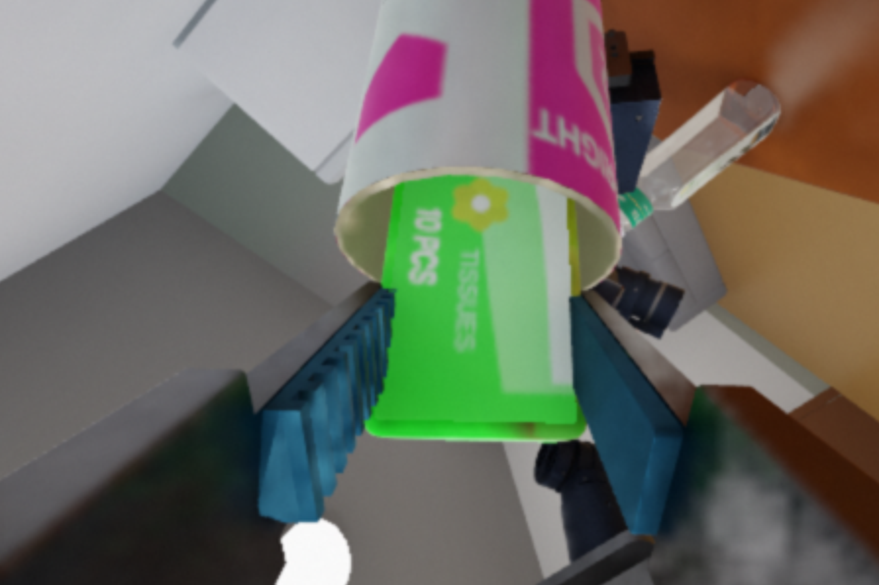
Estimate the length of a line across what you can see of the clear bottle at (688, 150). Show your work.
Real size ≈ 6.5 cm
Edge pixels: (674, 133), (712, 177)
Size in pixels = √((712 − 674)² + (177 − 133)²) = 58 px
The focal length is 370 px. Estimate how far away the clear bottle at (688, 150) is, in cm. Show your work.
Distance from the camera = focal length × real size ÷ size in pixels = 370 × 6.5 ÷ 58 = 41.5 cm
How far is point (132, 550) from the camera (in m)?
0.025
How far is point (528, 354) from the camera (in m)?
0.077
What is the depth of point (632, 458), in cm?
4.5
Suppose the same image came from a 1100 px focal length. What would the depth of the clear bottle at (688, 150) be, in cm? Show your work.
Distance from the camera = focal length × real size ÷ size in pixels = 1100 × 6.5 ÷ 58 = 123.3 cm
